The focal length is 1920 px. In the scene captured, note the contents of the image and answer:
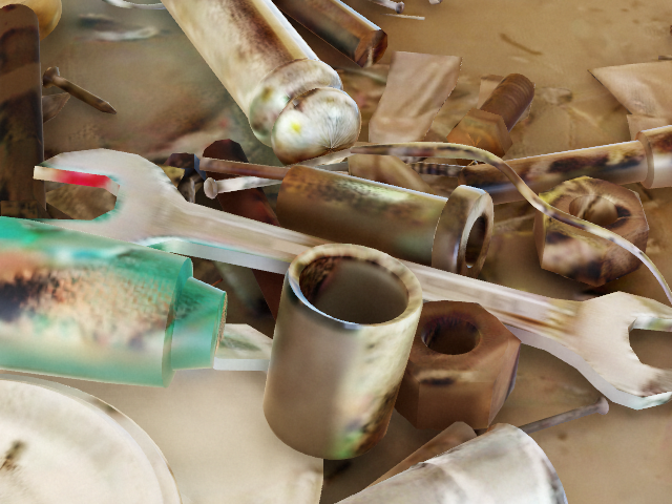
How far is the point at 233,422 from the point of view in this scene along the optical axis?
416mm

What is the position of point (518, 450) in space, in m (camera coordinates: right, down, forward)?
(0.036, 0.039, 0.377)

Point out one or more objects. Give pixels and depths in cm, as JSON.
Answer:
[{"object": "short hollow cylinder", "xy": [322, 305], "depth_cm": 41.1}, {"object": "flat pinkish-tan scrap", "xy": [407, 81], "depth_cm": 52.2}]

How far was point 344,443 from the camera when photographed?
40.2cm

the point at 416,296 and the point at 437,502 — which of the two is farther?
the point at 416,296

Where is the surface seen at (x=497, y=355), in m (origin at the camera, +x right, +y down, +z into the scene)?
(0.035, 0.022, 0.413)

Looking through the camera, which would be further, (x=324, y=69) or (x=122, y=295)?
(x=324, y=69)

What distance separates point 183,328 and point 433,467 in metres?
0.064

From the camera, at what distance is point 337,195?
456 mm

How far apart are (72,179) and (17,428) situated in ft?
0.240

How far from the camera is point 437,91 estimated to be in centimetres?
51.9

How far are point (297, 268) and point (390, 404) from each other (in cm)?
3.5

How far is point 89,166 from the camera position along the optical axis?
0.448m

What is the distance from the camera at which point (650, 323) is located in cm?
44.6

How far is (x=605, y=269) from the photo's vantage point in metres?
0.457

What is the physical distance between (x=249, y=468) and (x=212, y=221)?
65mm

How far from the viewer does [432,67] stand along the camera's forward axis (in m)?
0.527

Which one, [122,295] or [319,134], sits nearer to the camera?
[122,295]
